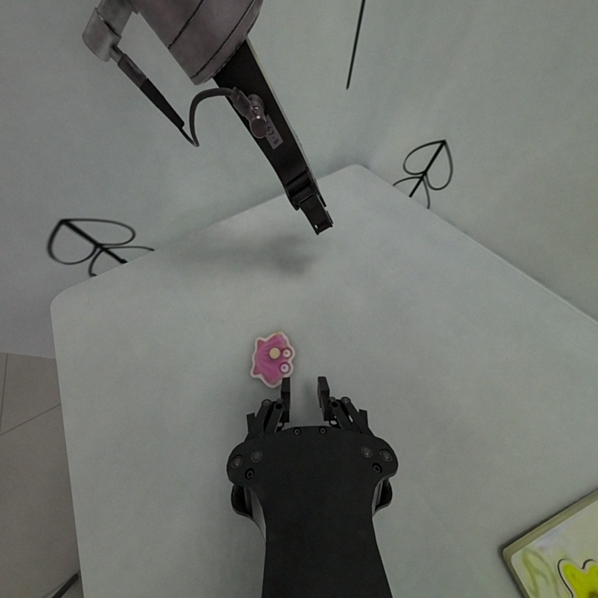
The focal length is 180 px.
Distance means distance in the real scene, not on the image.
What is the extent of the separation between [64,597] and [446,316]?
1391 millimetres

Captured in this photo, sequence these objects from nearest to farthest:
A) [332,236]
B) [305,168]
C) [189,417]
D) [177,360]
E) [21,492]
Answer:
1. [305,168]
2. [189,417]
3. [177,360]
4. [332,236]
5. [21,492]

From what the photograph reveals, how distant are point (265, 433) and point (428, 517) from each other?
18.3 centimetres

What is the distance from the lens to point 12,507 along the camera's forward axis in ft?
2.269

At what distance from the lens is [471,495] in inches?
6.79

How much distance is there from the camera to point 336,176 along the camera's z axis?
0.394 m

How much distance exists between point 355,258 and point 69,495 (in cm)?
133.1

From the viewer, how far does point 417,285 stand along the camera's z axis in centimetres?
27.4

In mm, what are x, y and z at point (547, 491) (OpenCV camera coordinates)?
(233, 180, 174)

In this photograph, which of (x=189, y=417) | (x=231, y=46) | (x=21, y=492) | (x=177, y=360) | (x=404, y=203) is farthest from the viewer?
(x=21, y=492)

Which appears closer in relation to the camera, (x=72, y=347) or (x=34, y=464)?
(x=72, y=347)

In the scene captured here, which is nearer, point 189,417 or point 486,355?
point 189,417

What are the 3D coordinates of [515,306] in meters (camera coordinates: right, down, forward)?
(0.305, 0.010, 0.260)

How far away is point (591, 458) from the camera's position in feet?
0.609

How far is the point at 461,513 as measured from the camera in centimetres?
16.7

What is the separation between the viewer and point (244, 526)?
6.40 inches

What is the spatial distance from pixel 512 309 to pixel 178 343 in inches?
17.81

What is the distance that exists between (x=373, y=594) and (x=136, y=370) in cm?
26.8

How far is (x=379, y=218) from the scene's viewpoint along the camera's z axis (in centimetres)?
33.6

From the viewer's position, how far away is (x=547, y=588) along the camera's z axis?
142 millimetres

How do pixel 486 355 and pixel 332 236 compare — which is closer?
pixel 486 355

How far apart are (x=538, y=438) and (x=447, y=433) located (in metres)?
0.093

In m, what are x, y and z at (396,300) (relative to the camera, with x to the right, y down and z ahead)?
(0.140, 0.001, 0.262)
